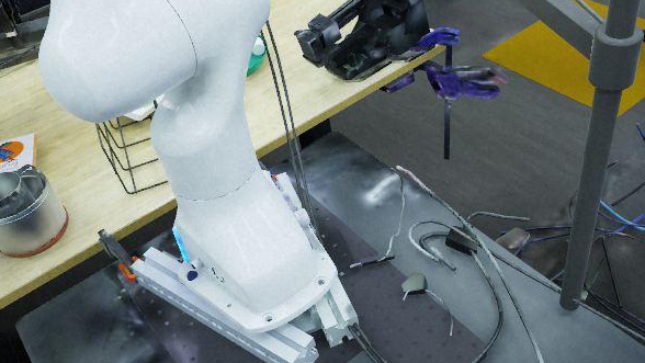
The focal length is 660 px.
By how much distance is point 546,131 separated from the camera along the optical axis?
2.20 metres

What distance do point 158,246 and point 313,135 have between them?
0.74 meters

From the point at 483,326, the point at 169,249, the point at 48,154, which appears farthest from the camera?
the point at 48,154

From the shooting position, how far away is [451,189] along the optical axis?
6.775 feet

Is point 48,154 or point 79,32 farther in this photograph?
point 48,154

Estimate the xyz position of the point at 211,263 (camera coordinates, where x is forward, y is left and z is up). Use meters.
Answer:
(0.812, 0.136, -0.101)

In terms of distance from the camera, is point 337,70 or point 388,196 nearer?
point 388,196

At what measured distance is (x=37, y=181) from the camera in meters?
1.06

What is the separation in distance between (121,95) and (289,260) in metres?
0.28

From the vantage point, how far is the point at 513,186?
2.03m

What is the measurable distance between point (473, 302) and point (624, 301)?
3.319 ft

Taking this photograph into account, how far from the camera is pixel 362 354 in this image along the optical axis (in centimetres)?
78.5

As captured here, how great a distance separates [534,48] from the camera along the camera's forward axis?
2.55m

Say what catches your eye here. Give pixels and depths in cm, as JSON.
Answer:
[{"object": "silver steel bowl", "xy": [34, 228], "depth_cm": 100.0}]

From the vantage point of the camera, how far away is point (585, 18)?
0.60 metres

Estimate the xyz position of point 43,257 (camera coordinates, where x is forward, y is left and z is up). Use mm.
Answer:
(1025, 430, -117)

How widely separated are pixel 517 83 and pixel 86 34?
6.709ft

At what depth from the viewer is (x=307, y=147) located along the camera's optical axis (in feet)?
3.79
